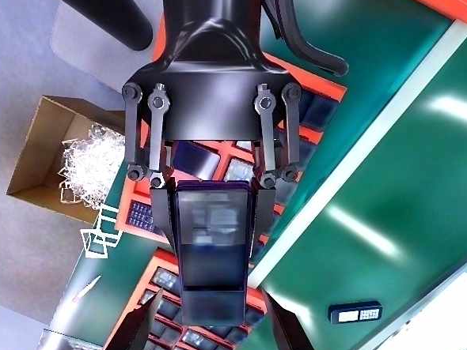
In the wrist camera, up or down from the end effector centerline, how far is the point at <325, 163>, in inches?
4.2 up
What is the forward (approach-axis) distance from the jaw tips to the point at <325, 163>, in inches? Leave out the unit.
7.0
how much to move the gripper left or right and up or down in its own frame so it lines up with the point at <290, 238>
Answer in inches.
6.4 right, then 2.0 down
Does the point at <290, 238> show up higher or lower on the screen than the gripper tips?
higher
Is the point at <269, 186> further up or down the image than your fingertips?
up
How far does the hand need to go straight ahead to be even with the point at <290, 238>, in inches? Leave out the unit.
8.9
